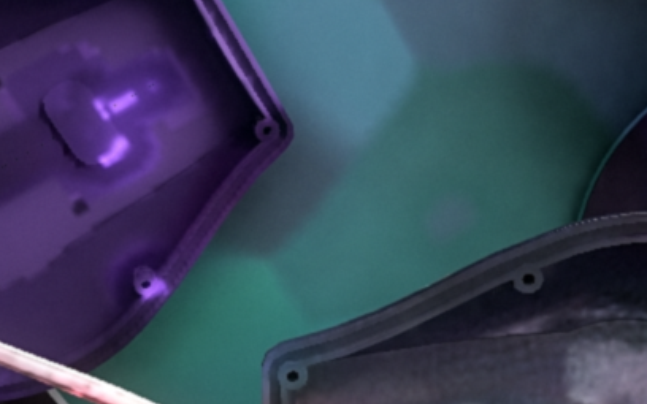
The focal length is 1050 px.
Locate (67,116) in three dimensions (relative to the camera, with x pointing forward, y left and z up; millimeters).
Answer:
(234, 57, 19)

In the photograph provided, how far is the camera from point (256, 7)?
0.239 meters

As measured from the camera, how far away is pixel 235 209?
10.02 inches

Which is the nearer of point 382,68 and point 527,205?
point 382,68

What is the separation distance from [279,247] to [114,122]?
0.052m

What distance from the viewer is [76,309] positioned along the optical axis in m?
0.246

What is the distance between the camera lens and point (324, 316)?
269 millimetres

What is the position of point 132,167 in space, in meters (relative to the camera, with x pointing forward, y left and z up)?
(0.242, 0.044, 0.008)

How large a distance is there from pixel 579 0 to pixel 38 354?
0.503 feet

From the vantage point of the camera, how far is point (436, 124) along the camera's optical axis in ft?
0.846

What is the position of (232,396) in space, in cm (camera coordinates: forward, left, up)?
(27.1, 2.4, -5.0)

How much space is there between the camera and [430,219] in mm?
266

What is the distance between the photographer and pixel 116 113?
0.237m

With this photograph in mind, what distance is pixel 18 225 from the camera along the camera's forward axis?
0.242 m

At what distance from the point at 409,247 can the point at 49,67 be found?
0.325 feet

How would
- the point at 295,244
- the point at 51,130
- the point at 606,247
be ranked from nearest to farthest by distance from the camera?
the point at 606,247, the point at 51,130, the point at 295,244

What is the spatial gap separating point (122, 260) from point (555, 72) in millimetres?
114

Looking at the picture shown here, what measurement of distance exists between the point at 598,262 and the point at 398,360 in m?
0.041

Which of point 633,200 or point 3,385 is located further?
point 633,200

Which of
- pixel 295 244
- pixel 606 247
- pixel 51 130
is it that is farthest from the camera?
pixel 295 244

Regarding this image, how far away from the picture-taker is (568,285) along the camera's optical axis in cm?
19.4

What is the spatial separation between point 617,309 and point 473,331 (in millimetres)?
28
